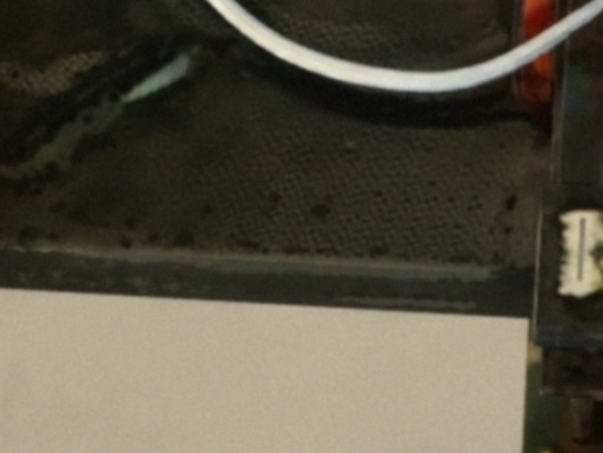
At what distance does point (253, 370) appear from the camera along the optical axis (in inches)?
63.11

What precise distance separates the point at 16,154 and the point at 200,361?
2.428 ft

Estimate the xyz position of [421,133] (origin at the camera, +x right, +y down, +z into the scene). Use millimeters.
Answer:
(26, -20, 863)

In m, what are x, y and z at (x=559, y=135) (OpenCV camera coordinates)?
(0.055, -0.019, 0.839)

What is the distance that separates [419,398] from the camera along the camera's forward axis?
5.225ft

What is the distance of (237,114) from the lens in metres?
0.869

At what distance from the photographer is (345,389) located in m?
1.597

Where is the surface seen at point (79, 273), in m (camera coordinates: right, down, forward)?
(-0.049, 0.011, 0.873)

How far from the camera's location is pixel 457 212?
0.855 metres

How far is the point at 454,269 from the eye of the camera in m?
0.850

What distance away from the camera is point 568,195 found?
807 mm

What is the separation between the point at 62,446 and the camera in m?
1.597

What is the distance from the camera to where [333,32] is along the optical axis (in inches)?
34.44
